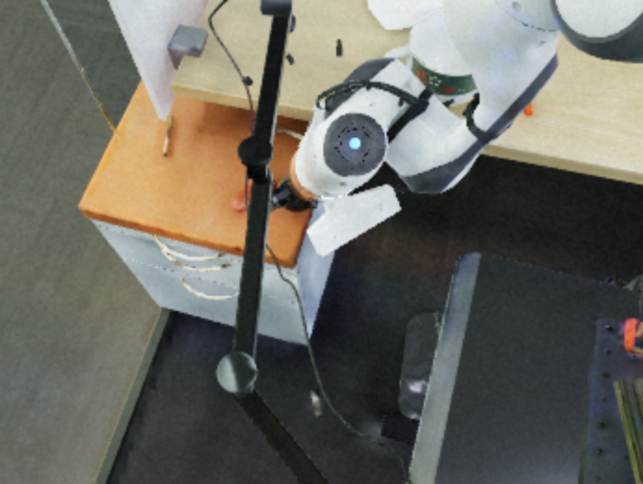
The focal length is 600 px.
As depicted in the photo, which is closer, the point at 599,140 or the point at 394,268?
the point at 599,140

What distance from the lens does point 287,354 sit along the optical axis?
145.2cm

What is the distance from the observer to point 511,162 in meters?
1.68

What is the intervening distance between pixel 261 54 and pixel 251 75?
0.04 m

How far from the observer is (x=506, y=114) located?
1.936ft

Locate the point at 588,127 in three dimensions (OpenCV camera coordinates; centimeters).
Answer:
(37.1, -16.0, 86.4)

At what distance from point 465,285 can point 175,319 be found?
982 millimetres

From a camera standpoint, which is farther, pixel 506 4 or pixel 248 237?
pixel 248 237

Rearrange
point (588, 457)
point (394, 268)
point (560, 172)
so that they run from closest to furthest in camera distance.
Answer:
1. point (588, 457)
2. point (394, 268)
3. point (560, 172)

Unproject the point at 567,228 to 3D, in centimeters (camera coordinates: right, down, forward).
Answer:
(63.1, -3.5, 158.7)

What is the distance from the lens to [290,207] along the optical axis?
975 mm

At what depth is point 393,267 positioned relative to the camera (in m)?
1.55

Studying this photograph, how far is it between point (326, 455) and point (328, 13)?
93.0cm

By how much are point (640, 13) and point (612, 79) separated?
63.8cm

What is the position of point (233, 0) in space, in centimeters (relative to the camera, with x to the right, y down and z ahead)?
(-14.8, -39.8, 98.5)

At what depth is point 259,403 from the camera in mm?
582

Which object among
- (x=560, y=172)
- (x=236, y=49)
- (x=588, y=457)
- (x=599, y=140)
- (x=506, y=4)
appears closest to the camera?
(x=506, y=4)

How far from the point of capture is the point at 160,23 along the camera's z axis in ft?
3.02

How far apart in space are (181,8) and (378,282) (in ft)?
2.71

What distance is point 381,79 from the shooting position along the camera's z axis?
0.69 metres

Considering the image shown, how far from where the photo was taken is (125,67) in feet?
6.07

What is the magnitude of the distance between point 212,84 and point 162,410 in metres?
0.83
